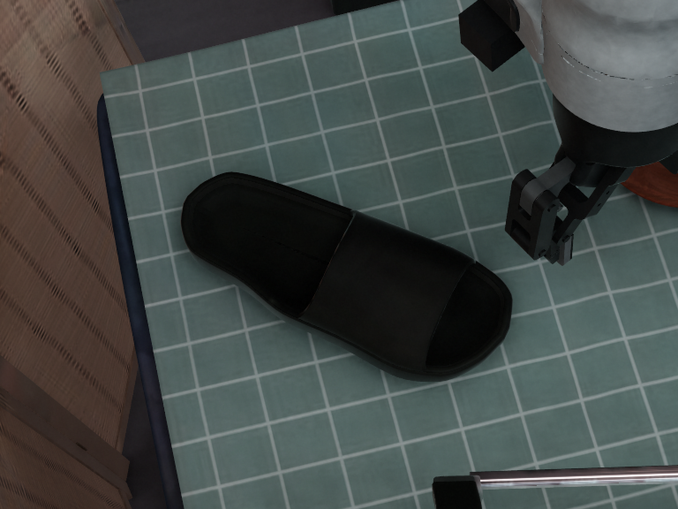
Q: Camera-to-black slipper at <334, 257> range, in mm? Format: JSON
A: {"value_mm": 881}
Q: Distance of the shoe rack at <450, 498> from the lens, in mm? Format: JSON
A: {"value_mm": 522}
Q: need distance pixel <109, 59> to pixel <274, 34>
Use mm. Format: JSON
A: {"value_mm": 460}
Q: Checking: how far is pixel <109, 59> from my camera right now, in mm? Format: JSON
A: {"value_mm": 1433}
Q: Looking at this photo, is pixel <274, 34> farther from the camera than pixel <417, 331>? Format: JSON
A: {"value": true}
Q: hey which is further back, pixel <134, 148> or pixel <45, 367>
Format: JSON
A: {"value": "pixel <45, 367>"}
Q: Measure how far the black slipper at <334, 257> and pixel <45, 367> are from each other. Use mm. Format: JSON
A: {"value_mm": 535}
Q: Estimate the distance from the camera to pixel <358, 66>. Use mm. Format: JSON
A: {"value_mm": 1016}
